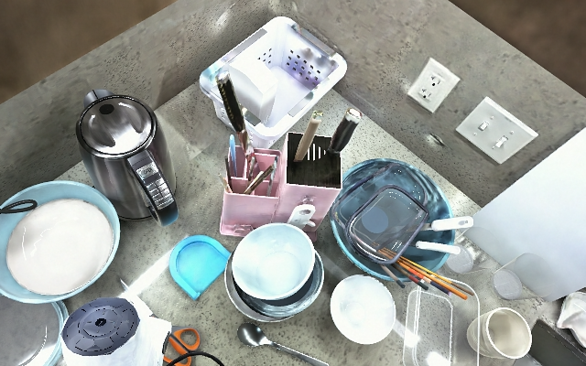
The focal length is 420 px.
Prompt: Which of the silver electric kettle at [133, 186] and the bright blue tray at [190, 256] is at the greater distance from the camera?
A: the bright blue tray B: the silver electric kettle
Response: A

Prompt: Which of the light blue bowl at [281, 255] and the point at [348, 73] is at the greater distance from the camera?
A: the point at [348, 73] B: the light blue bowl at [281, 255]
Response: A

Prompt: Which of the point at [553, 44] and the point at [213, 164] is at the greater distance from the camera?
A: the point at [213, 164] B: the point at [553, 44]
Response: A

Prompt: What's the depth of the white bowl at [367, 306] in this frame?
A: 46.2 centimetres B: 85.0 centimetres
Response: B

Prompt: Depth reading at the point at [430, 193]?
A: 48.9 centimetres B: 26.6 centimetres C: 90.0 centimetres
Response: C

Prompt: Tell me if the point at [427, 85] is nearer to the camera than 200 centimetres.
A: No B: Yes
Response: B

